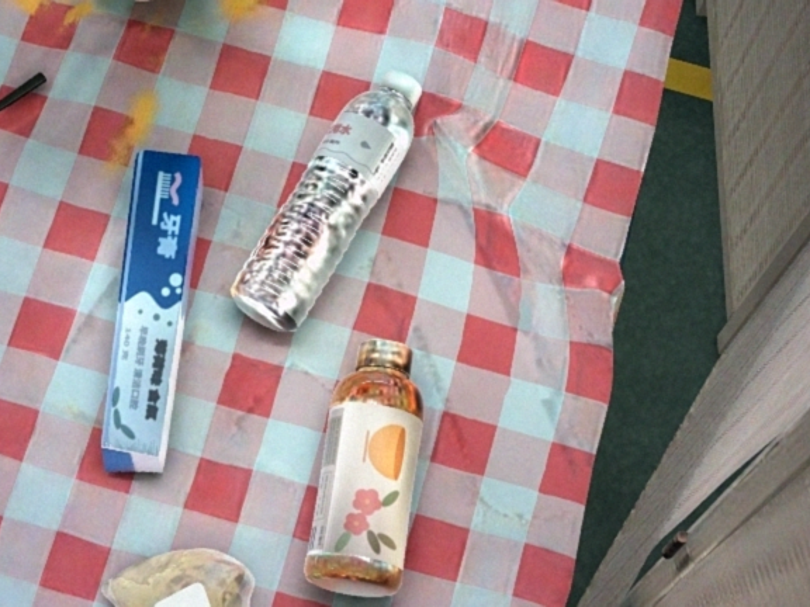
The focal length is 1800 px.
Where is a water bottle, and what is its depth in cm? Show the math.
Location: (387, 127)
Edge pixels: (256, 321), (398, 93)
Apparent size = sqrt((398 - 256)**2 + (321 - 93)**2) = 269 px
True size ~ 19.8 cm
Depth = focal length * true size / apparent size = 1800 * 19.8 / 269 = 132.5 cm
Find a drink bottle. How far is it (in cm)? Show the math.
Location: (345, 530)
Edge pixels: (320, 474), (413, 487)
Apparent size = sqrt((413 - 320)**2 + (487 - 474)**2) = 94 px
True size ~ 6.3 cm
Depth = focal length * true size / apparent size = 1800 * 6.3 / 94 = 120.6 cm
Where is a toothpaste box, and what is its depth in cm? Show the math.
Location: (169, 203)
Edge pixels: (133, 470), (171, 153)
Apparent size = sqrt((171 - 133)**2 + (470 - 153)**2) = 319 px
True size ~ 23.1 cm
Depth = focal length * true size / apparent size = 1800 * 23.1 / 319 = 130.3 cm
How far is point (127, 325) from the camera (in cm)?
125.7
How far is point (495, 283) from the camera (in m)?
1.316
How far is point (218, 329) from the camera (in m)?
1.305
